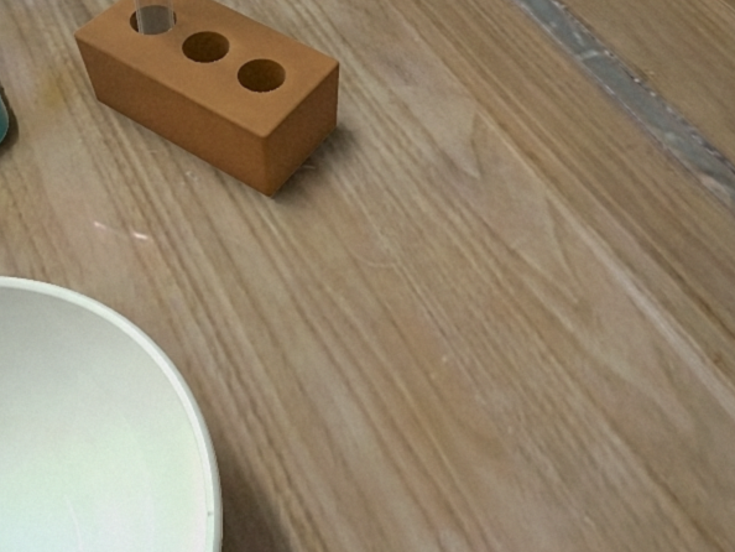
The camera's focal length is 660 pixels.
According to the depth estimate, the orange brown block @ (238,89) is 258 mm from the camera.
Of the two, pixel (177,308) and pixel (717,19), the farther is pixel (717,19).
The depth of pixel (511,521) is 219 mm.
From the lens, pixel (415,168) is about 294 mm away.
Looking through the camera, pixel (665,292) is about 269 mm away.
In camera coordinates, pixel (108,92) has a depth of 288 mm.
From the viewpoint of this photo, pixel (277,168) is 270 mm away.
